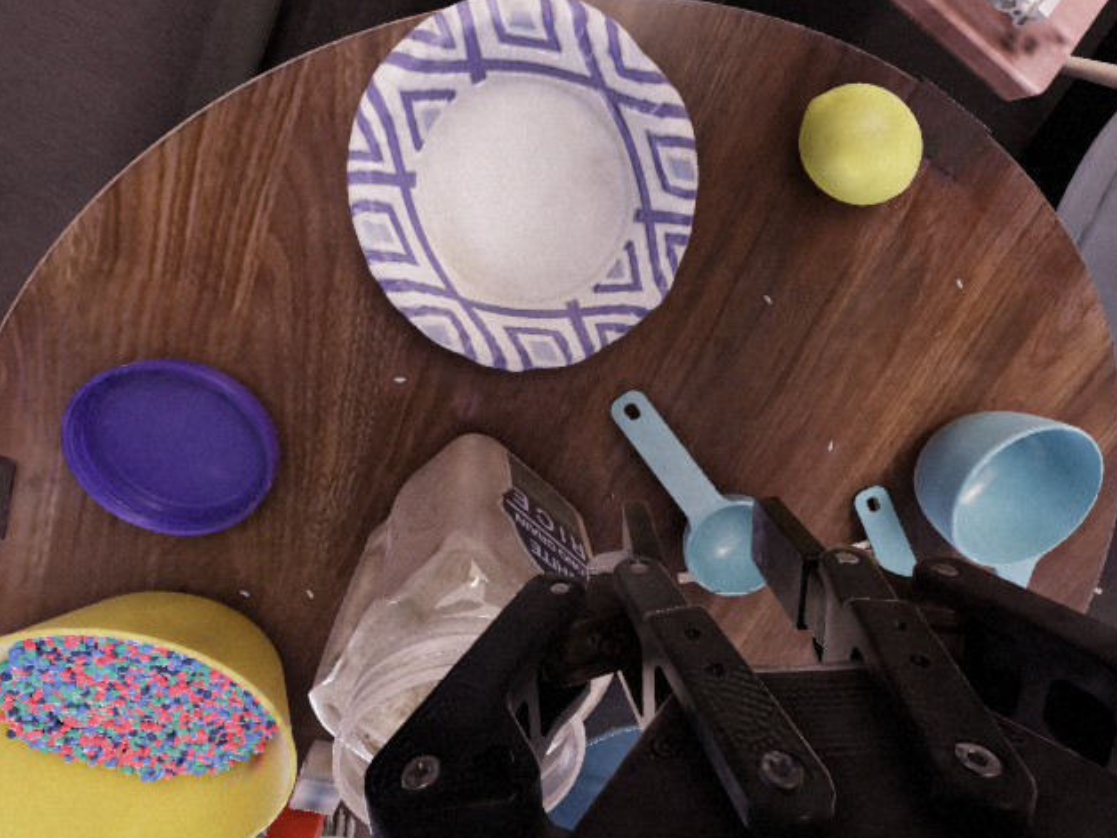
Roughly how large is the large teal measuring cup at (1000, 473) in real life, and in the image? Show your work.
True size: about 9.6 cm
Edge pixels: (944, 426), (1071, 533)
Apparent size = sqrt((1071 - 944)^2 + (533 - 426)^2) = 166 px
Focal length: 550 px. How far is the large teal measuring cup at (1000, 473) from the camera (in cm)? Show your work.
Depth = focal length * true size / apparent size = 550 * 9.6 / 166 = 31.8 cm
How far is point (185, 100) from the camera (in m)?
0.817
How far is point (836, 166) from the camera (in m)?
0.247
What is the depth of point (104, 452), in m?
0.282
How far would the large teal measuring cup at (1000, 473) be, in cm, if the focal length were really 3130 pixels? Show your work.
Depth = focal length * true size / apparent size = 3130 * 9.6 / 166 = 181.0 cm
